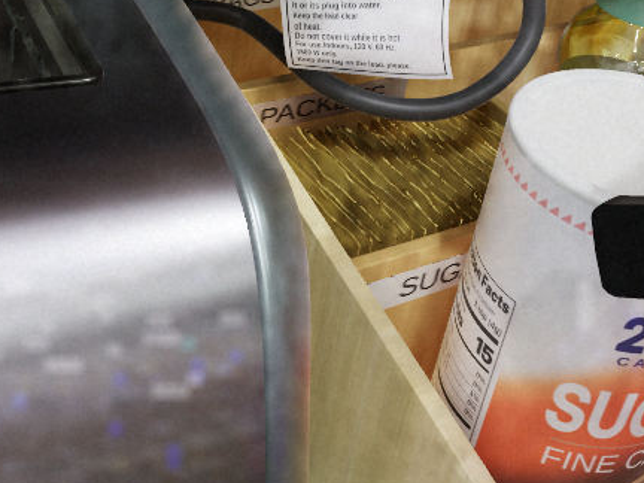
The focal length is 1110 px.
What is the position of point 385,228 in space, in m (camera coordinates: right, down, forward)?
(0.021, -0.004, 0.370)

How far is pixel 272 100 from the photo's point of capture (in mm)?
397

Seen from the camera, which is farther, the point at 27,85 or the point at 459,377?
the point at 459,377

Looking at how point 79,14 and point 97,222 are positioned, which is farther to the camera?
point 79,14

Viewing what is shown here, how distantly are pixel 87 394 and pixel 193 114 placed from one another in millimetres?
64

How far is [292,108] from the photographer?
40.4cm

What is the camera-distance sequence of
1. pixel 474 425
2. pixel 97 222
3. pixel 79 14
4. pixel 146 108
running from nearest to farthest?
pixel 97 222
pixel 146 108
pixel 79 14
pixel 474 425

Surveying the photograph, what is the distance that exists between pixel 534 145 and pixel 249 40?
22.4cm

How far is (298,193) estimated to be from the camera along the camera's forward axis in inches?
14.21

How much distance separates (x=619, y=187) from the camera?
0.924ft

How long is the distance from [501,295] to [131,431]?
0.409 feet

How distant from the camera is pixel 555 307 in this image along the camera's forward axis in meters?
0.295

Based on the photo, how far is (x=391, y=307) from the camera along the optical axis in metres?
0.376

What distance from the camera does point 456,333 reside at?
335mm

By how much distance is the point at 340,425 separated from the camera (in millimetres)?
367

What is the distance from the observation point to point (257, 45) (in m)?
0.488

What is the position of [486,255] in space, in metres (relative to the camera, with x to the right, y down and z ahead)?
(0.046, 0.004, 0.312)

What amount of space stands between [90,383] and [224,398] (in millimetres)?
29

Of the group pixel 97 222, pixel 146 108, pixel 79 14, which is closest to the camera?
pixel 97 222

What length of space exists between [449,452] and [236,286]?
0.389 ft

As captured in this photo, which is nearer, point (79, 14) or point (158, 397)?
point (158, 397)

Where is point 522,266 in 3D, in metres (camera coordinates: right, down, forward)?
(0.053, 0.007, 0.297)

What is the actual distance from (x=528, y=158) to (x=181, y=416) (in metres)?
0.116
